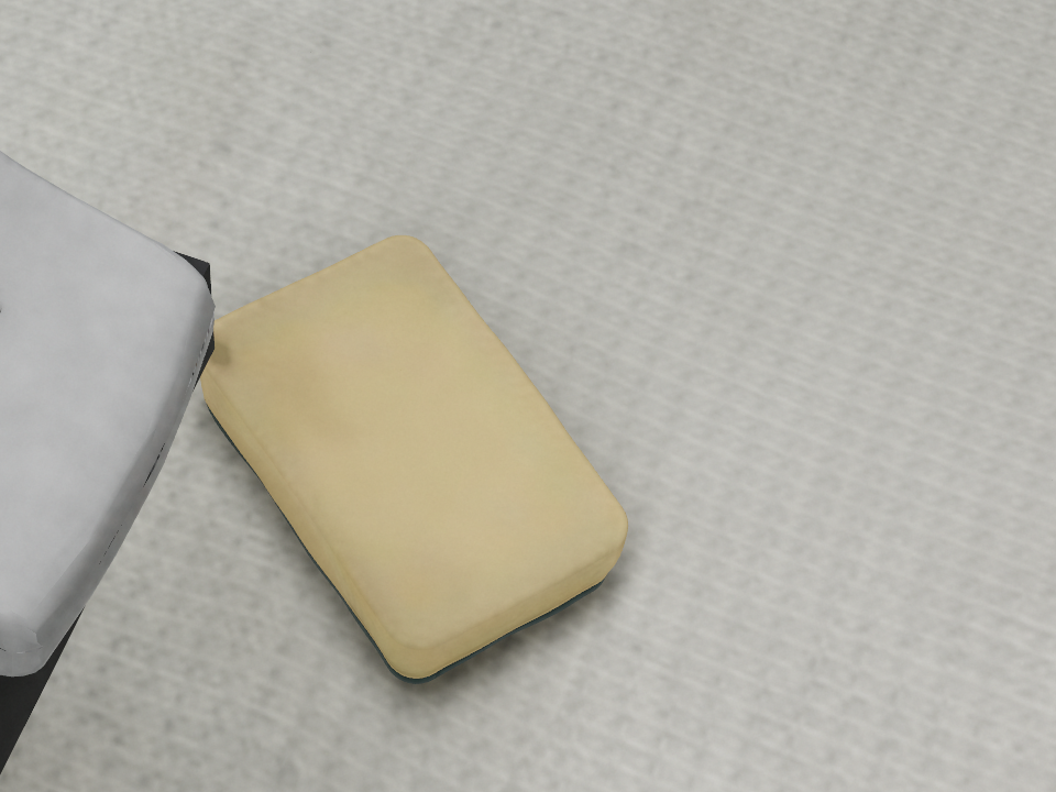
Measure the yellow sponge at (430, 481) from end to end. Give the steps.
Actual size ≈ 11.7 cm
Edge pixels: (291, 283), (531, 625)
Size in the image = √((531 - 291)² + (625 - 283)²) = 418 px
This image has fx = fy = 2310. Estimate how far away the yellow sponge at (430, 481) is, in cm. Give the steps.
Distance from the camera = focal length · actual size / size in the image = 2310 · 11.7 / 418 = 64.7 cm
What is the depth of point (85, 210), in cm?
33.0
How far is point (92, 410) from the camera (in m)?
0.317
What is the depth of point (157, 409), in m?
0.322
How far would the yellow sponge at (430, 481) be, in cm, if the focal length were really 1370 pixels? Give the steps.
Distance from the camera = focal length · actual size / size in the image = 1370 · 11.7 / 418 = 38.3 cm
